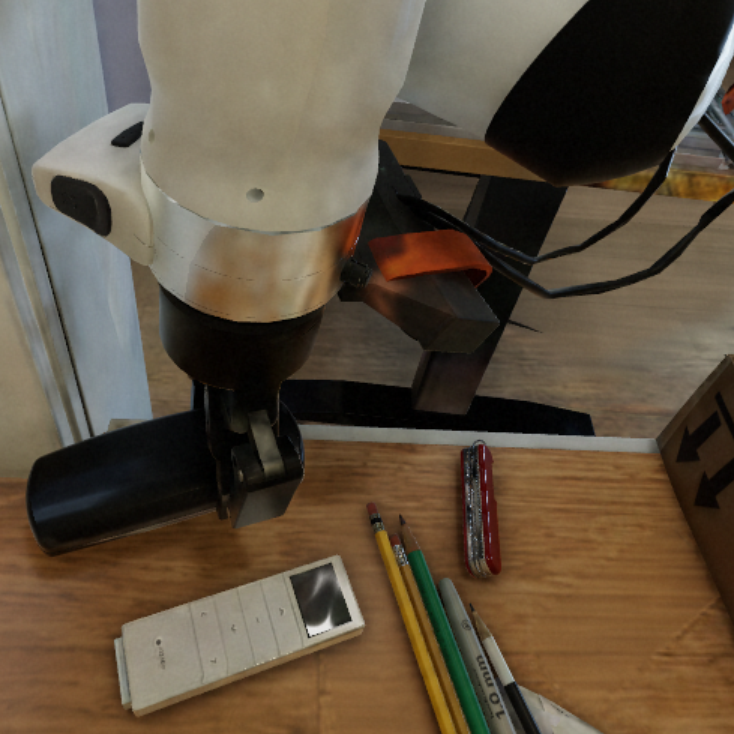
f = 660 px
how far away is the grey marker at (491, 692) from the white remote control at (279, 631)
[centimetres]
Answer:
It's about 12.0 cm.
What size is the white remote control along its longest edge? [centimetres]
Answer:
Roughly 13.3 cm.
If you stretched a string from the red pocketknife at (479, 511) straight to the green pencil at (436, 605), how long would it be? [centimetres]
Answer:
roughly 6.4 cm
